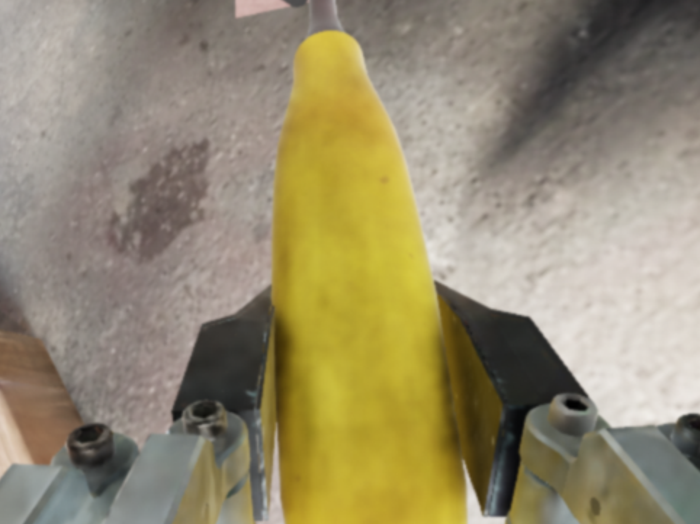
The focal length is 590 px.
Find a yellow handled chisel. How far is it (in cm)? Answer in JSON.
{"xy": [333, 196], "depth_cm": 11.7}
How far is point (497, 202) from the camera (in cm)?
32.6
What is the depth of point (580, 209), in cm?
30.5
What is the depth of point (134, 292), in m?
0.445
